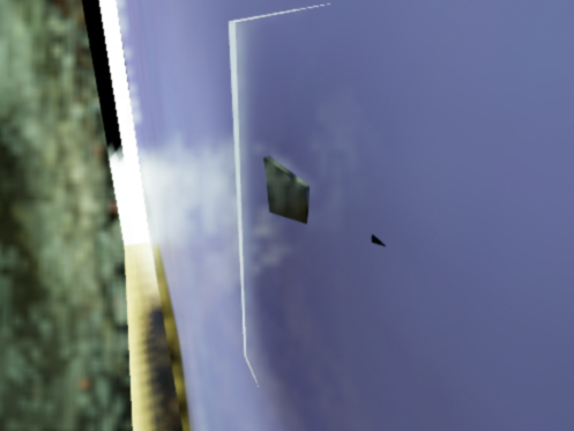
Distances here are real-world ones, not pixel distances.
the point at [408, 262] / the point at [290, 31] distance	52 mm
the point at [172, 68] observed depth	251 mm
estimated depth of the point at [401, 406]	57 mm
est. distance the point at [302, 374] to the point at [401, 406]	44 mm
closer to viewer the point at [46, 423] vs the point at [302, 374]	the point at [302, 374]
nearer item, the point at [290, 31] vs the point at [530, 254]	the point at [530, 254]
